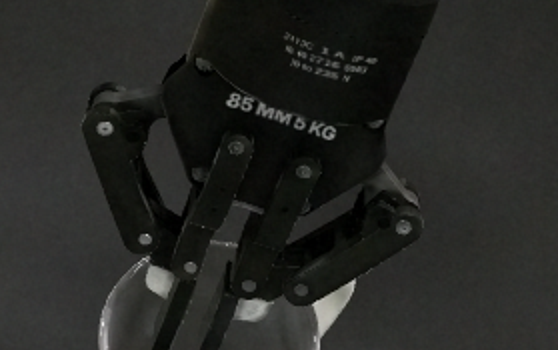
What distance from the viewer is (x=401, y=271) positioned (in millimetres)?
745

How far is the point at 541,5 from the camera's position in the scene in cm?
84.9

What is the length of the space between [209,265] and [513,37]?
301 millimetres

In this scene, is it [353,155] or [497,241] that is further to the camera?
[497,241]

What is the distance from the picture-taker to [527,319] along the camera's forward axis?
2.414ft

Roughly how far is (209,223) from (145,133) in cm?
4.0

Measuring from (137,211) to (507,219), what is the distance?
0.285m

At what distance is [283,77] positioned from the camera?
1.597 ft

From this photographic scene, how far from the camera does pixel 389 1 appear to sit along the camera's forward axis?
1.571ft

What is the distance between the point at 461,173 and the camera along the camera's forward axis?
78.1cm

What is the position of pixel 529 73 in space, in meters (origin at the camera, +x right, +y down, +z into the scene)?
(0.140, -0.057, 0.821)

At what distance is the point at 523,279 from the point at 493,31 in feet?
0.528

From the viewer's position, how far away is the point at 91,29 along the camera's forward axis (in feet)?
2.669

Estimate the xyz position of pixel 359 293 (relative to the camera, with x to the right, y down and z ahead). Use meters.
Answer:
(0.040, 0.059, 0.737)

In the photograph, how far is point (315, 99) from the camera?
0.490 meters

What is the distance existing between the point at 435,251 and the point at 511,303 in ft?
0.154

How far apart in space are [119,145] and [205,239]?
0.158 ft

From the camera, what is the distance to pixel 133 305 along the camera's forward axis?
602 mm

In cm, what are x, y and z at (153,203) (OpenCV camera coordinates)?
(-4.7, 1.0, 55.9)
